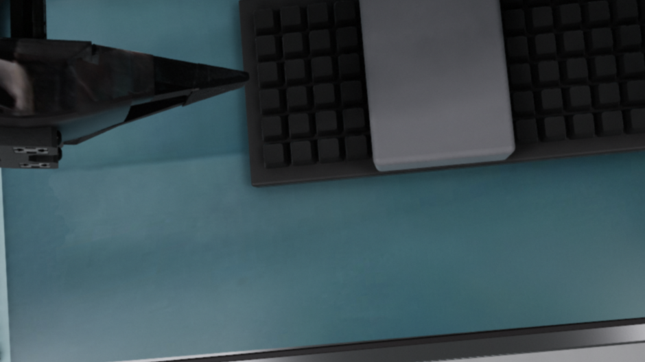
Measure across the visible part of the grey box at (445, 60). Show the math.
True size ≈ 8.7 cm
Endpoints: (365, 69), (504, 54)
Size in the image = √((504 - 365)² + (69 - 54)²) = 140 px
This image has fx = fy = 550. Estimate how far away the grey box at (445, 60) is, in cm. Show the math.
Distance from the camera = focal length × true size / size in the image = 550 × 8.7 / 140 = 34.2 cm
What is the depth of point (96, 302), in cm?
38.9
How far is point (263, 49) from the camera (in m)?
0.377
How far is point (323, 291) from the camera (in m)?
0.383
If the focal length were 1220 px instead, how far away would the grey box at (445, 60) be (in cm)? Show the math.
Distance from the camera = focal length × true size / size in the image = 1220 × 8.7 / 140 = 75.8 cm
